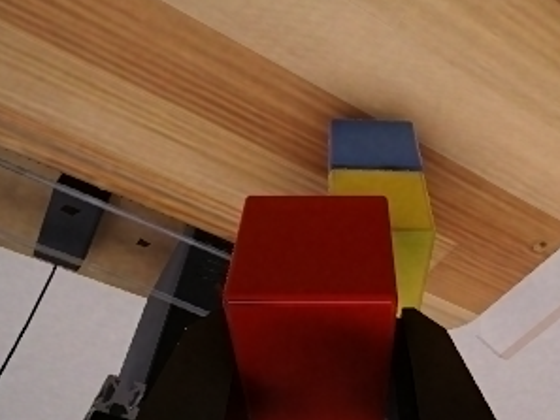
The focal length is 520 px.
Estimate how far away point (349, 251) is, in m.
0.094
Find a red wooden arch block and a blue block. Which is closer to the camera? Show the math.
Red wooden arch block: at (291, 260), depth ≈ 9.3 cm
Blue block: at (379, 144), depth ≈ 16.3 cm
Comparison: 9.3 < 16.3
Answer: red wooden arch block
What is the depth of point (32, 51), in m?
0.162
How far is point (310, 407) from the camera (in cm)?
10.8
